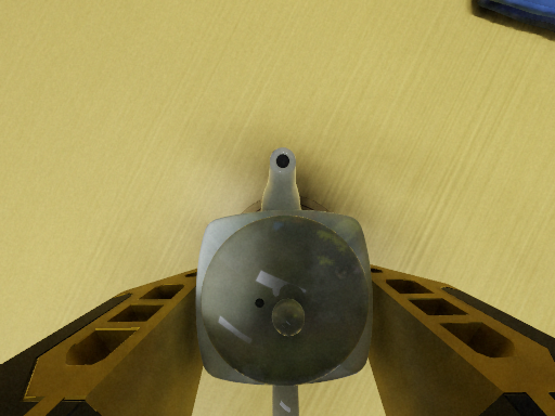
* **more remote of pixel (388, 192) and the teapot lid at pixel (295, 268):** pixel (388, 192)
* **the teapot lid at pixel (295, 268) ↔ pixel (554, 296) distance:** 9.1 inches
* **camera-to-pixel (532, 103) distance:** 5.7 inches
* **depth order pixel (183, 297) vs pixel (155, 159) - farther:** pixel (155, 159)
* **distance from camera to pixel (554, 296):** 5.6 inches
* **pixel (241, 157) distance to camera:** 5.8 inches
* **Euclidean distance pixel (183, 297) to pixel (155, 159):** 5.1 inches
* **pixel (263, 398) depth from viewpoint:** 5.7 inches
